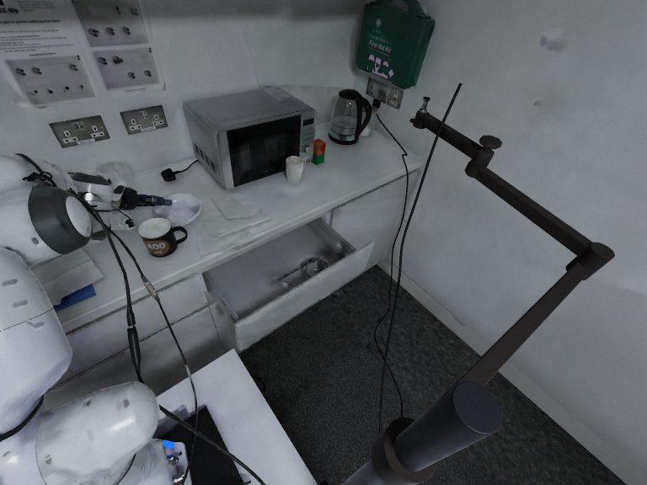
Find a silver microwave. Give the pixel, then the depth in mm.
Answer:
(220, 141), 1033 mm

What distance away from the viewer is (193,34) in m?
1.06

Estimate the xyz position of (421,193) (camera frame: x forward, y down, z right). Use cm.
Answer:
(163.4, -27.1, 53.9)

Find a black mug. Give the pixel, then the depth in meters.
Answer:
[157, 245], 0.898 meters

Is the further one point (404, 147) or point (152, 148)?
point (404, 147)

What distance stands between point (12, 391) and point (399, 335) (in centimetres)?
172.8

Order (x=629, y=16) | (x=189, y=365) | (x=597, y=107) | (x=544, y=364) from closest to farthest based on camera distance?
(x=629, y=16)
(x=597, y=107)
(x=189, y=365)
(x=544, y=364)

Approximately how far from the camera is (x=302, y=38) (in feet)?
4.35

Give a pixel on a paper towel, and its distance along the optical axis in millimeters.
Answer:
(210, 245), 989 millimeters

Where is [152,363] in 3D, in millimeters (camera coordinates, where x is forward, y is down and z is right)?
(1113, 452, -641)

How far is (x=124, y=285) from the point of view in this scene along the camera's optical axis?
859 mm

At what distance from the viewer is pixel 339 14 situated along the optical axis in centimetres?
137.2

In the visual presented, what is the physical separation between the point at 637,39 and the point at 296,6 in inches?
45.04

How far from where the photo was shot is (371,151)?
153.7 cm

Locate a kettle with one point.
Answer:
[340,119]

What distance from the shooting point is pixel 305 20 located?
1.29 metres

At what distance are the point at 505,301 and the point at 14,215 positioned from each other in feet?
5.81

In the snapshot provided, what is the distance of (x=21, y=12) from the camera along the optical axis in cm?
78.5

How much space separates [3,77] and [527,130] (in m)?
1.70

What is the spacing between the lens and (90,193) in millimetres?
761

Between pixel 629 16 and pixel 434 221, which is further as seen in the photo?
pixel 434 221
